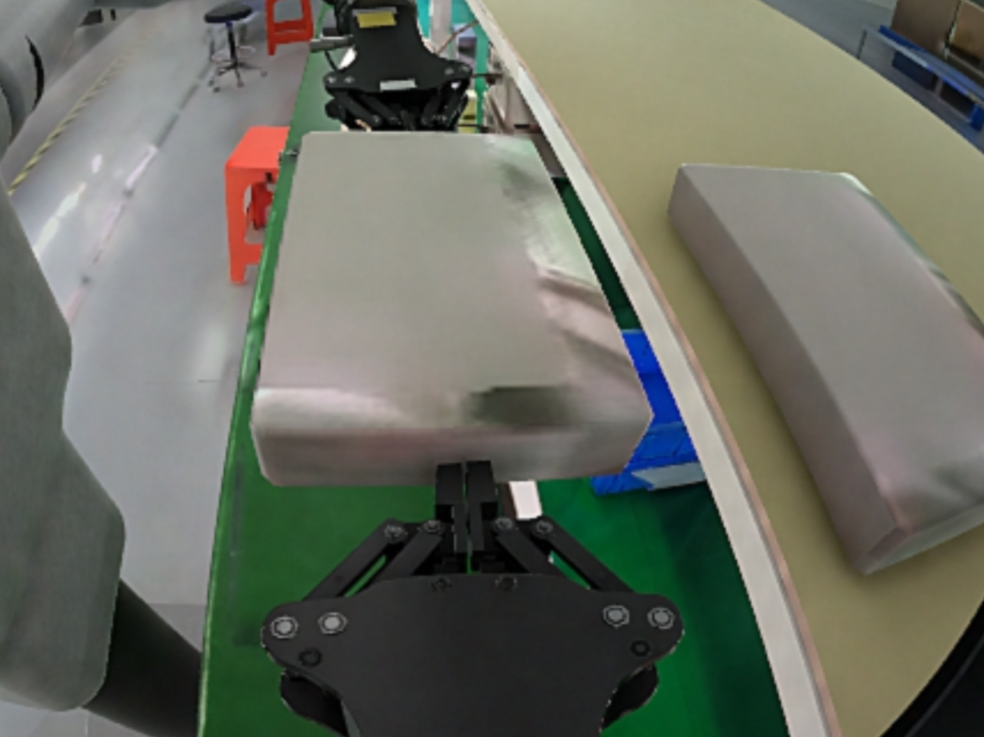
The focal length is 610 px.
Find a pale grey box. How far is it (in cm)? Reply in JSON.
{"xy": [404, 268], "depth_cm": 21.5}
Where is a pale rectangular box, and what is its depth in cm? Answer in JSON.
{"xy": [863, 358], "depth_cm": 17.2}
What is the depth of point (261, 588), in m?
0.539
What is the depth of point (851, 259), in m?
0.213
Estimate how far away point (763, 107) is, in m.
0.404
